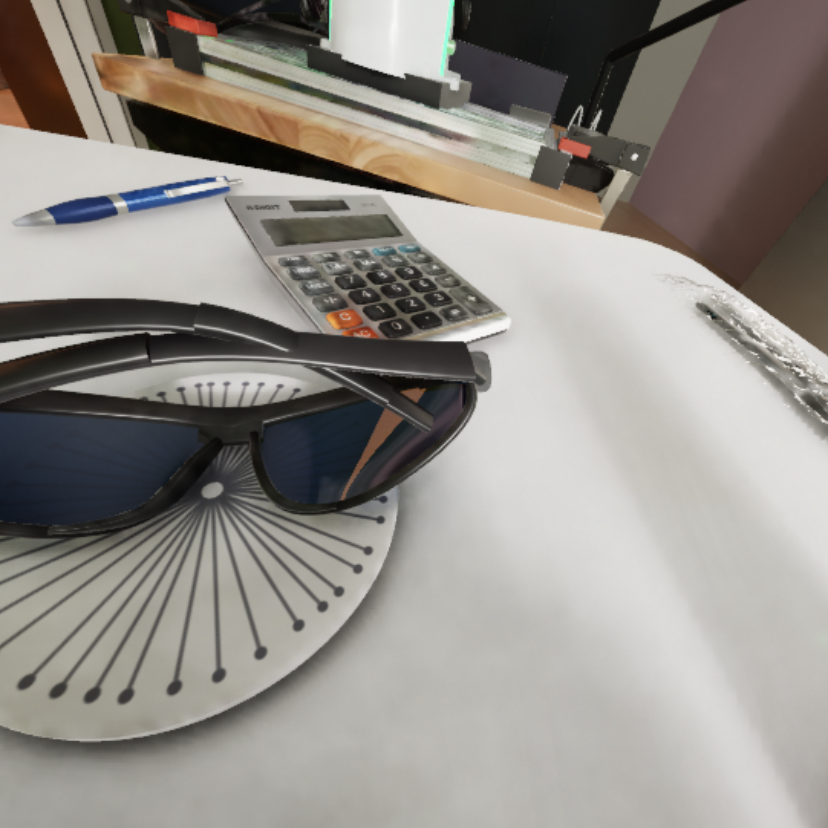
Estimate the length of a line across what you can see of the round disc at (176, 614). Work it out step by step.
Physical size ≈ 4.9 cm
Edges: (148, 520), (208, 717)
Size in the image = √((208 - 148)² + (717 - 520)²) = 206 px
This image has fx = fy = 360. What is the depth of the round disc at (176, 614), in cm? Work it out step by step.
Distance = focal length × physical size / size in the image = 360 × 4.9 / 206 = 8.6 cm
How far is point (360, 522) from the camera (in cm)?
10.4
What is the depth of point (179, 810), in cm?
6.7
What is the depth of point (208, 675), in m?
0.075
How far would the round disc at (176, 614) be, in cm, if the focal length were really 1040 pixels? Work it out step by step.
Distance = focal length × physical size / size in the image = 1040 × 4.9 / 206 = 24.7 cm
